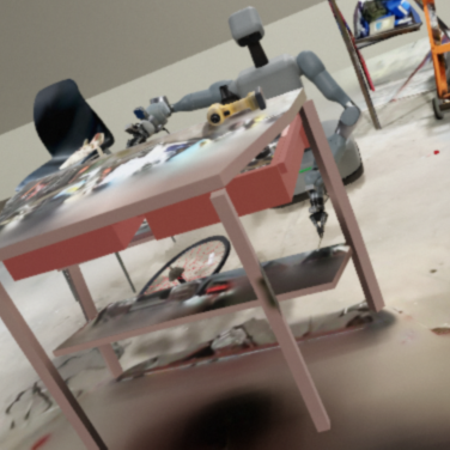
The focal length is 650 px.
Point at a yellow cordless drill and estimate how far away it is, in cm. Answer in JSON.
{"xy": [219, 111], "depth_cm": 207.1}
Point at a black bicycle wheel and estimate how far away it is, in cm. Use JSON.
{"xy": [174, 274], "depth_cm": 309.0}
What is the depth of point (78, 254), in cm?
207.7
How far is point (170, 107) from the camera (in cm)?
323.8
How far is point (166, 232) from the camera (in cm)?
197.5
